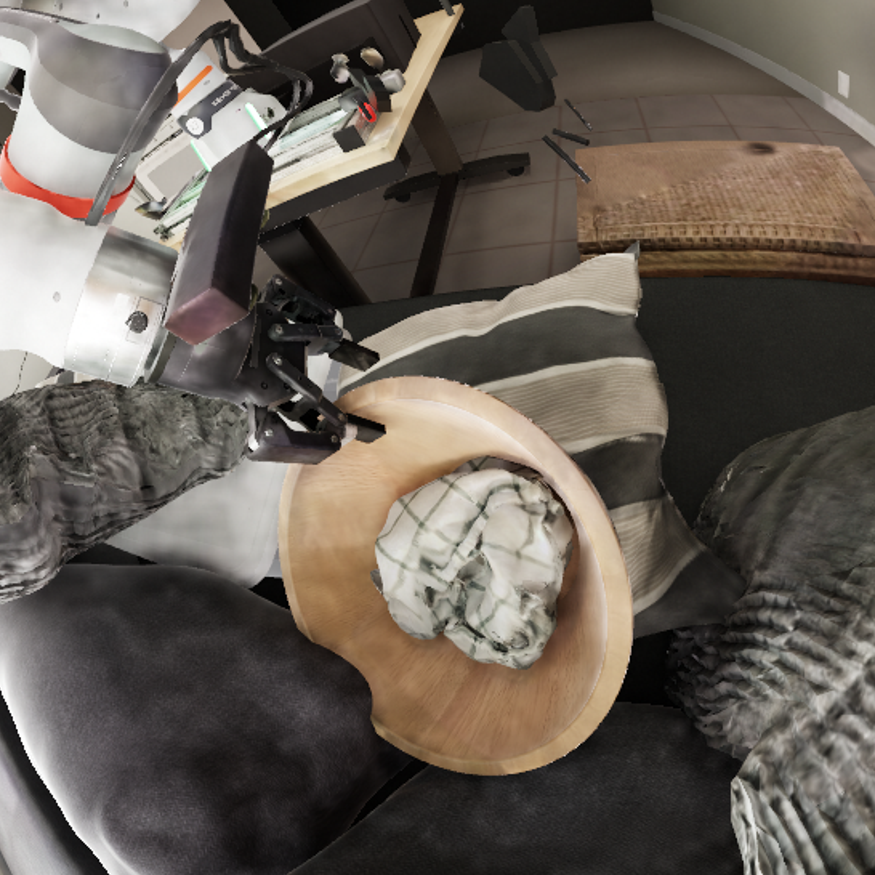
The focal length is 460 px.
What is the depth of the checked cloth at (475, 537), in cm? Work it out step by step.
Actual span ~ 16.2 cm
Opposite edges: (453, 644), (492, 456)
Apparent span = sqrt((492 - 453)**2 + (644 - 456)**2) = 192 px
Depth = focal length * actual span / apparent span = 460 * 16.2 / 192 = 38.8 cm
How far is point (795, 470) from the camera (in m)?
0.242
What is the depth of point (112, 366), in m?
0.211
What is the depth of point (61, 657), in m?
0.284
